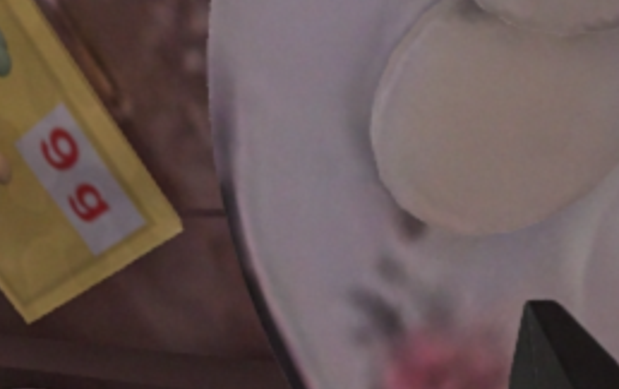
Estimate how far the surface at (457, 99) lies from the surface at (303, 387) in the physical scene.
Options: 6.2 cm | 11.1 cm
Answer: 6.2 cm
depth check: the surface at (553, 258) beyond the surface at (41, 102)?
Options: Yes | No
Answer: No
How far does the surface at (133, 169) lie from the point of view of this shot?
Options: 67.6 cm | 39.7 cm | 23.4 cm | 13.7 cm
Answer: 23.4 cm
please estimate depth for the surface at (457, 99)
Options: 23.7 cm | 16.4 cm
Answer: 16.4 cm
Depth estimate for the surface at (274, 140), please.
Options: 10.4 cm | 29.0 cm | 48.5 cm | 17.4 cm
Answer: 17.4 cm
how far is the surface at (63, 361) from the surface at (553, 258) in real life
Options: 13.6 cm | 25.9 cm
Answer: 13.6 cm
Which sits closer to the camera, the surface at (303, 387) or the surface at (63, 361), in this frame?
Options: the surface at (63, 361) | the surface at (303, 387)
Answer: the surface at (303, 387)
